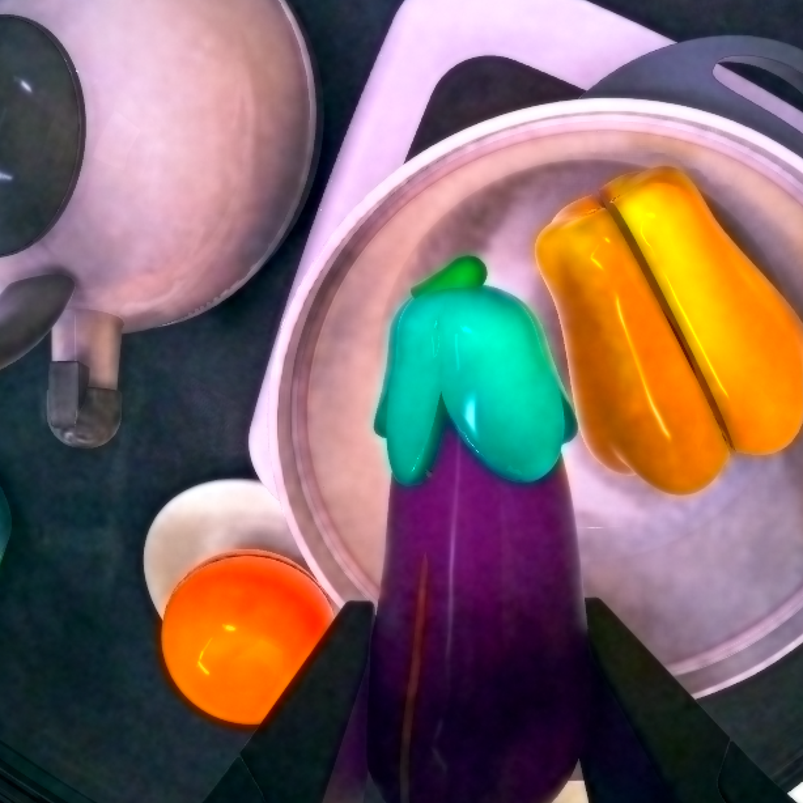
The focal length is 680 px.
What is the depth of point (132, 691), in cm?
29.3
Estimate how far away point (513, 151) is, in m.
0.109
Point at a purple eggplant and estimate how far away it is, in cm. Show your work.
Pixel: (464, 555)
Edges: (384, 546), (579, 551)
Apparent size = √((579 − 384)² + (551 − 546)²) = 195 px
Real size ≈ 2.4 cm
Distance = focal length × real size / apparent size = 680 × 2.4 / 195 = 8.4 cm
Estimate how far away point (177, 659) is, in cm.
19.8
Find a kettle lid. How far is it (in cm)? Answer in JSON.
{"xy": [11, 173], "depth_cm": 12.1}
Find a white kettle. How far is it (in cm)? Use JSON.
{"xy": [212, 130], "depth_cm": 13.9}
